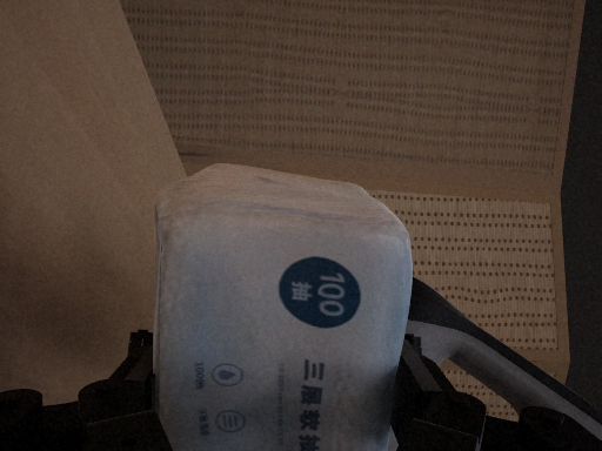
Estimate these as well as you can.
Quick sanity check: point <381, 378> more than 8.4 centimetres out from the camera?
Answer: Yes
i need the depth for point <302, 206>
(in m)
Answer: ~0.125 metres
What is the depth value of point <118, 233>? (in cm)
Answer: ~51.2 centimetres
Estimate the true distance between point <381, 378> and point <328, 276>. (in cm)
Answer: ~3.4 centimetres
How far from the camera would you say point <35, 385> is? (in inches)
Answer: ~13.8 inches
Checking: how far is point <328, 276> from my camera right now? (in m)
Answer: ~0.116 metres
